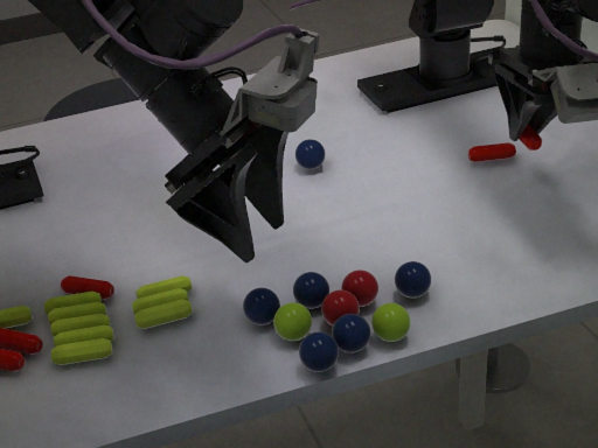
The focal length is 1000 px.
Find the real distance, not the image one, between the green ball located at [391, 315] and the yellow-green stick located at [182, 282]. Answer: 209 mm
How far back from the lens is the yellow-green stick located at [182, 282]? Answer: 944 mm
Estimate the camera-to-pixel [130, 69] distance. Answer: 790 mm
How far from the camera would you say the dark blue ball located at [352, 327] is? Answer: 851 mm
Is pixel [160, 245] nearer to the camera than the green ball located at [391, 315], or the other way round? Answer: The green ball located at [391, 315]
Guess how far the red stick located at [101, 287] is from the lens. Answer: 945 mm
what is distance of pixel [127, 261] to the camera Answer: 1003 mm
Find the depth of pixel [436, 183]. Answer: 1086 mm
